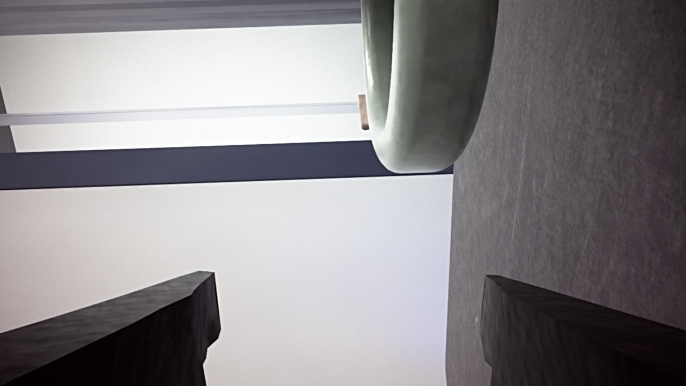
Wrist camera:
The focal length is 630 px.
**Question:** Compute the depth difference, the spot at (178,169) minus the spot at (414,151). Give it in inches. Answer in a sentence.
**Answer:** Subtracting the depth of the spot at (414,151) from that of the spot at (178,169) gives 57.8 inches.

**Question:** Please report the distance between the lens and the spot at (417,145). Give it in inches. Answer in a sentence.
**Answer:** The spot at (417,145) is at a depth of 2.6 inches.

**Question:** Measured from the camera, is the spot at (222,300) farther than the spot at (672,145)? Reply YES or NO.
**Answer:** YES

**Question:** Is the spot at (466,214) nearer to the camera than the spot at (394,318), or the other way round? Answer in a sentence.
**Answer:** In the comparison between the spot at (394,318) and the spot at (466,214), the closer to the camera is the spot at (466,214).

